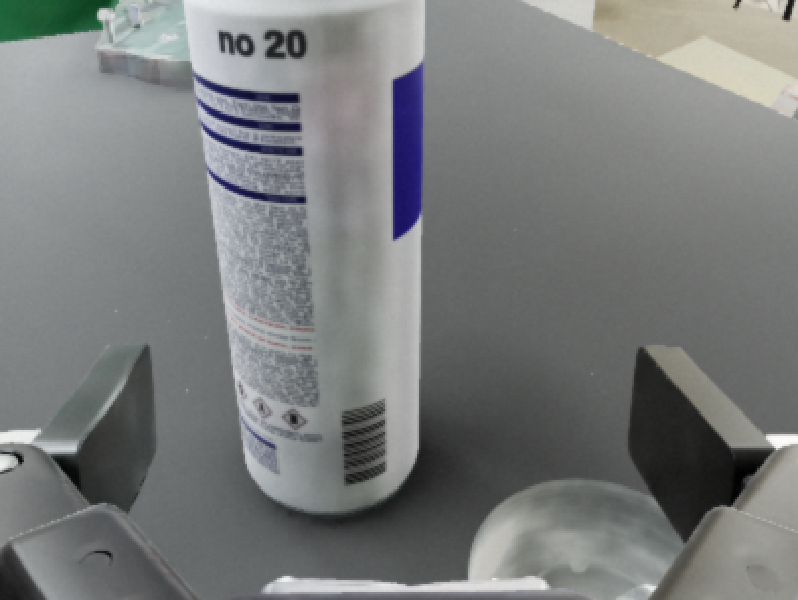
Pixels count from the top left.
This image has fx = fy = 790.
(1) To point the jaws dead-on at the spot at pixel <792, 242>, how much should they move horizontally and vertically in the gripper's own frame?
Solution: Right 0.211 meters and down 0.044 meters.
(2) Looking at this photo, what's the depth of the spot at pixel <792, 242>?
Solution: 0.391 meters.
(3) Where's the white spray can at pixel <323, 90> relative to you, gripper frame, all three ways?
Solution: Left 0.013 meters, up 0.049 meters and forward 0.040 meters.
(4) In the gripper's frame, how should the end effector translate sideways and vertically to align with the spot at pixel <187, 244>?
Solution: Left 0.093 meters and down 0.049 meters.
